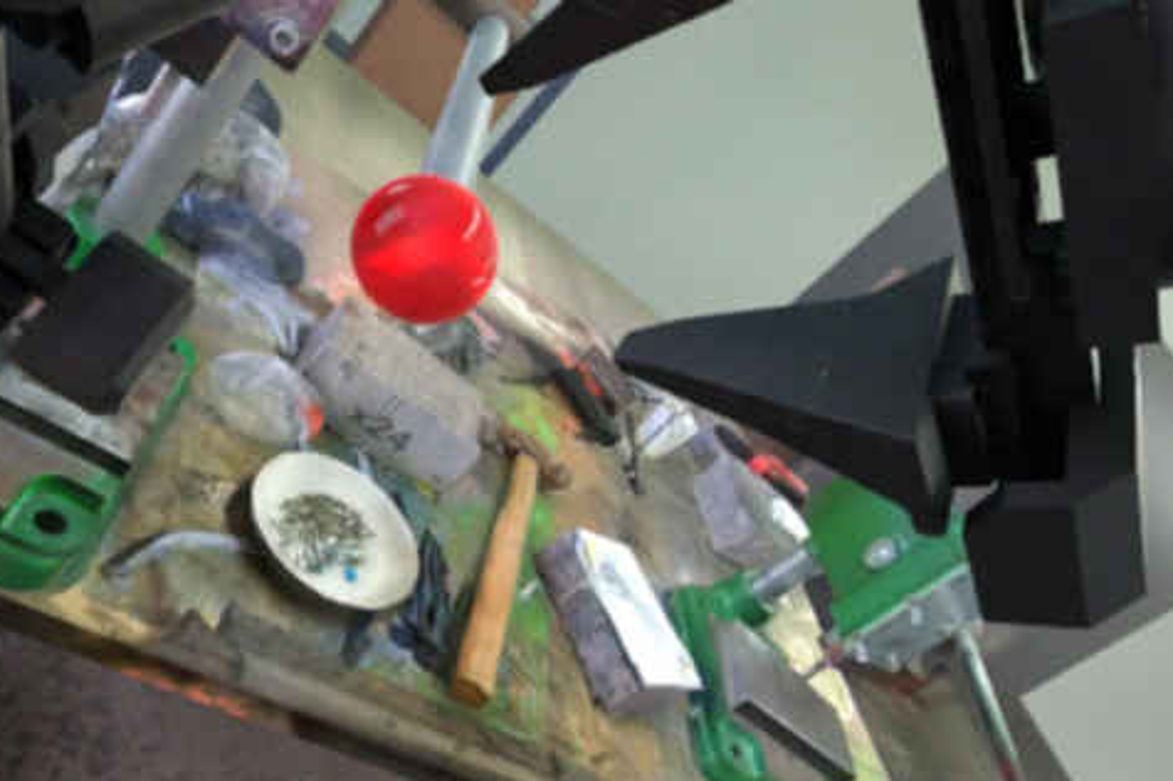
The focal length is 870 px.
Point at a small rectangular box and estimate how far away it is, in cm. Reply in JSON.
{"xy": [621, 572], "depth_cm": 73.5}
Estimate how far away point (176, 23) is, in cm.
26.7
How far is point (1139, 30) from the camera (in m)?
0.099
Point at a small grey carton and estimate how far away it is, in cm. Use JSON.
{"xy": [411, 428], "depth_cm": 64.6}
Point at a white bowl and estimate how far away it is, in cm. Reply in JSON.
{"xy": [379, 512], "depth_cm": 60.1}
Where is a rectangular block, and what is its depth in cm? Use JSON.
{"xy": [559, 574], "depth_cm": 71.5}
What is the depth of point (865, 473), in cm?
16.5
